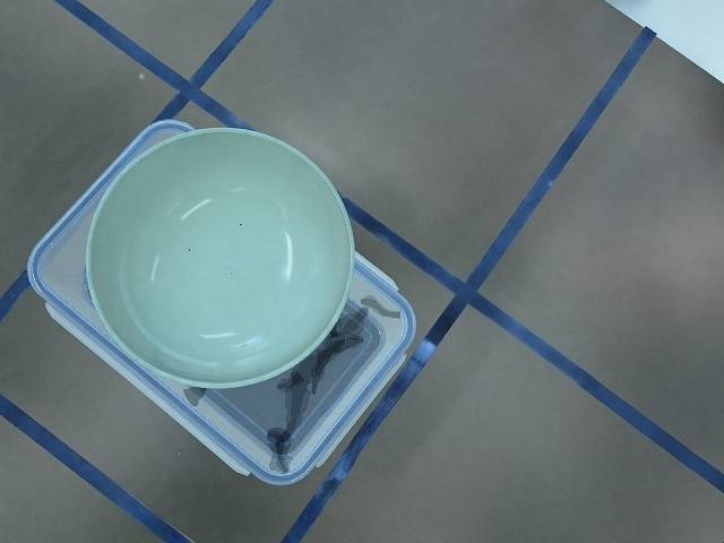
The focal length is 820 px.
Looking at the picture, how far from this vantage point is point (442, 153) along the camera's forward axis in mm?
571

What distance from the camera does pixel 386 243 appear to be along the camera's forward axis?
555 mm

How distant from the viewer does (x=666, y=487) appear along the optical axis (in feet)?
1.766

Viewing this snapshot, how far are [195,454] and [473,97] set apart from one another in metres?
0.309

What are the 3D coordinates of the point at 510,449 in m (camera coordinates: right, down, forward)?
(0.098, 0.117, 0.536)

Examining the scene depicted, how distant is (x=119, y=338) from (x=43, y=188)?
196mm

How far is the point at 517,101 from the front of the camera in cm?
58.2

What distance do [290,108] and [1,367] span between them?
10.07 inches

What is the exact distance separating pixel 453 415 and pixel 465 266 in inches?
3.97

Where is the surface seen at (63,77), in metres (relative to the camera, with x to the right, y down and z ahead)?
(-0.205, -0.133, 0.562)

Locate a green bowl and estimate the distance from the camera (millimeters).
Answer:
(179, 243), 462 millimeters

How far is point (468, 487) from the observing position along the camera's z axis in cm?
53.0

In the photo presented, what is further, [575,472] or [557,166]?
[557,166]

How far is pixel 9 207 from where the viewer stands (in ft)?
1.780

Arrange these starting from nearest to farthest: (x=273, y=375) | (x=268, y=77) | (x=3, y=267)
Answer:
(x=273, y=375) < (x=3, y=267) < (x=268, y=77)

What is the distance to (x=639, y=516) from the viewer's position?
0.534m

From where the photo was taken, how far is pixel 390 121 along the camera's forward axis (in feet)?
1.878
